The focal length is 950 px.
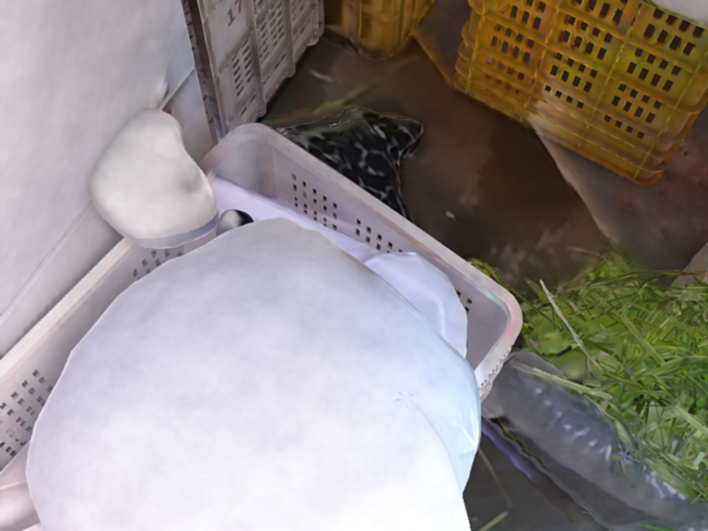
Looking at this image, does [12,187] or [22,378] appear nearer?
[12,187]

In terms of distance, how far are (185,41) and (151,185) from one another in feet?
0.579

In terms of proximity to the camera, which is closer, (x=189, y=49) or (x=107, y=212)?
(x=107, y=212)

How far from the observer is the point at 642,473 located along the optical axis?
46.04 inches

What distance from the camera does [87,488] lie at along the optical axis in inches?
31.95

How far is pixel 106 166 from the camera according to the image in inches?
39.56

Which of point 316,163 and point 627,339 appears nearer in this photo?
point 316,163

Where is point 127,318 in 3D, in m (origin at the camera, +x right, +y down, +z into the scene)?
(-0.213, 0.050, 0.896)

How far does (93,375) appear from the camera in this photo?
0.864 metres

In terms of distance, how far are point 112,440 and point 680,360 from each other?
2.321ft

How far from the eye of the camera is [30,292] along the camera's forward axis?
101.0cm

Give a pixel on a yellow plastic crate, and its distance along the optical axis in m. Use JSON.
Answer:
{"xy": [607, 138], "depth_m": 1.424}

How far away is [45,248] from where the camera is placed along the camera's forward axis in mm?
994

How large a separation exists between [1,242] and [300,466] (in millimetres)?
380

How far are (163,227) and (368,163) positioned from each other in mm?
459

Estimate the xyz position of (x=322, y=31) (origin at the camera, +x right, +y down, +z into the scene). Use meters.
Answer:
(-0.051, -0.374, 1.524)

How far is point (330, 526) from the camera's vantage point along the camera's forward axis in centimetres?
74.4

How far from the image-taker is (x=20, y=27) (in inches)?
30.97
